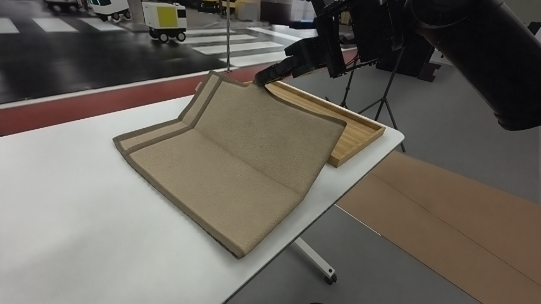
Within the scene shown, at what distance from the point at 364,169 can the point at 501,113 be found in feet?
0.893

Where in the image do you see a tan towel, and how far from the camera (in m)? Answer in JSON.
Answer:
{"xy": [245, 190], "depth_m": 0.442}

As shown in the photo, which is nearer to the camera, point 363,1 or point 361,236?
point 363,1

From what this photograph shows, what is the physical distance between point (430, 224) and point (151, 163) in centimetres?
163.2

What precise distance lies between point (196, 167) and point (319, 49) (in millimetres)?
322

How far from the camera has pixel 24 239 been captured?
33.4 centimetres

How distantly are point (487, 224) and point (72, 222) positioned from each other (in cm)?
206.9

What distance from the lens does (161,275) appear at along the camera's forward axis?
31.2 centimetres

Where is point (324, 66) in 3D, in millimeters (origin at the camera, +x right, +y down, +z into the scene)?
(97, -153, 417)

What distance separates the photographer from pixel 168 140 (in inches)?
21.44

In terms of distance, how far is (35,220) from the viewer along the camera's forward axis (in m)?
0.360

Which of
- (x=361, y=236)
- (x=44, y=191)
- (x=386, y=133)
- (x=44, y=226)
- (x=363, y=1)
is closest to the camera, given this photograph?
(x=363, y=1)

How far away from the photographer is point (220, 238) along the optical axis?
13.65 inches

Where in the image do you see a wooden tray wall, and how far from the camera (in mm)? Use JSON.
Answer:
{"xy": [374, 127], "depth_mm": 705}

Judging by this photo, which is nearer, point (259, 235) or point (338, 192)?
point (259, 235)

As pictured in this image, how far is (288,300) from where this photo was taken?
103.0cm

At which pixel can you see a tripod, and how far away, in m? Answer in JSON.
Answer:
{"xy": [383, 99], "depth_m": 2.165}

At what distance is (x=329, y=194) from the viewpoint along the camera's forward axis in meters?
0.471

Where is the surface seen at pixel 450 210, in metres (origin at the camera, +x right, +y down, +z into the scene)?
(1.205, 0.393, 1.562)

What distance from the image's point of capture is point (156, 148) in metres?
0.516
